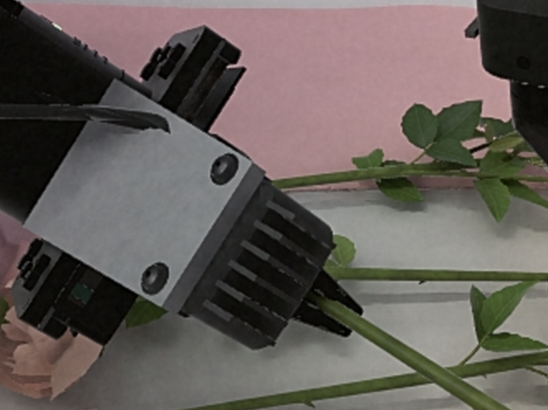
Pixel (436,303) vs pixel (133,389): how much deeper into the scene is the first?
The difference in camera distance, pixel (436,303) minus pixel (133,389), is 89 millimeters.

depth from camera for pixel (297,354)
The photo places pixel (297,354) at a depth of 561 millimeters.

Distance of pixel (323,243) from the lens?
Pixel (323,243) appears at a camera distance of 269 millimeters.

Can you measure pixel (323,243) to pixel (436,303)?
Straight-line distance, pixel (323,243) to pixel (436,303): 356 millimeters.

